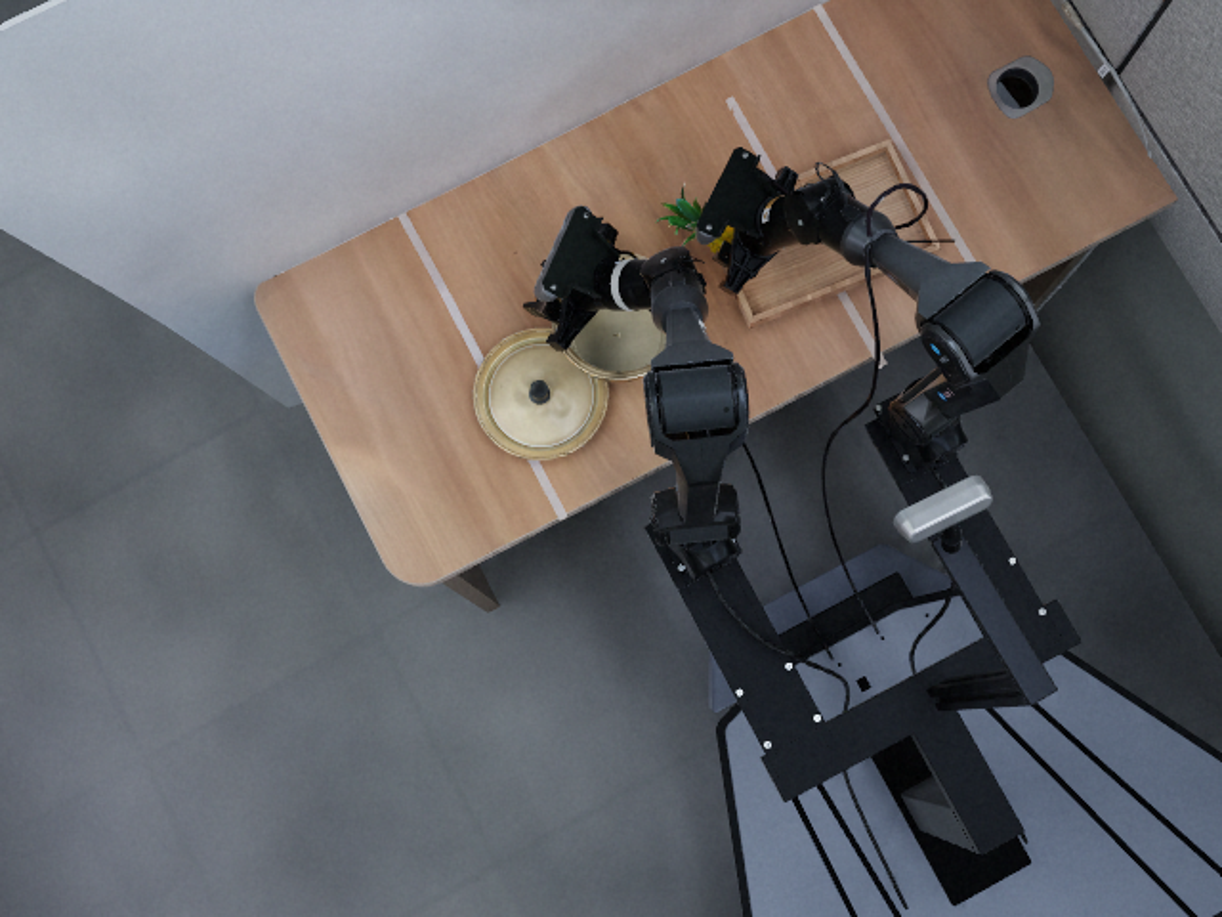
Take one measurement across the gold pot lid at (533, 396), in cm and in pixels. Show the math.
True size ~ 16.8 cm
Edges: (488, 353), (583, 445)
Apparent size = sqrt((583 - 488)**2 + (445 - 353)**2) = 132 px
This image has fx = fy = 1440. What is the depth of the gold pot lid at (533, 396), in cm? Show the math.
Depth = focal length * true size / apparent size = 1440 * 16.8 / 132 = 183.3 cm
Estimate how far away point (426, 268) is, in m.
1.847
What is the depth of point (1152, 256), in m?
1.976
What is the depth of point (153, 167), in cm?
140.2
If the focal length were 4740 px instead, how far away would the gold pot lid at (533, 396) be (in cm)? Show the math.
Depth = focal length * true size / apparent size = 4740 * 16.8 / 132 = 603.3 cm
